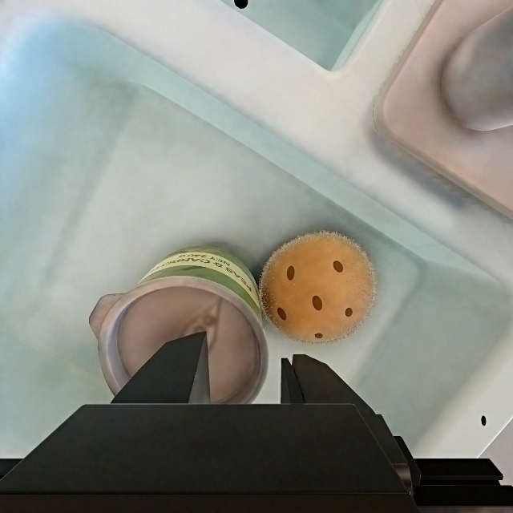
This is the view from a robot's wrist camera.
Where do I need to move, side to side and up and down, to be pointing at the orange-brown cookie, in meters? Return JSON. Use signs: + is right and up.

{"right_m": 0.034, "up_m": 0.018}

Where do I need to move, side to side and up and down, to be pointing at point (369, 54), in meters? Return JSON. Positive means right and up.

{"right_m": 0.039, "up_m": 0.099}

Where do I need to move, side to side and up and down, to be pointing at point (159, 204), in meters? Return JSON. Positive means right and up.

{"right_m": -0.047, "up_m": 0.047}

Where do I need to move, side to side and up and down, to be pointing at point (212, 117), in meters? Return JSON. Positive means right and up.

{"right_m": -0.016, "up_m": 0.086}

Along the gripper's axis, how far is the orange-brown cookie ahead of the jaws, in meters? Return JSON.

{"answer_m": 0.053}

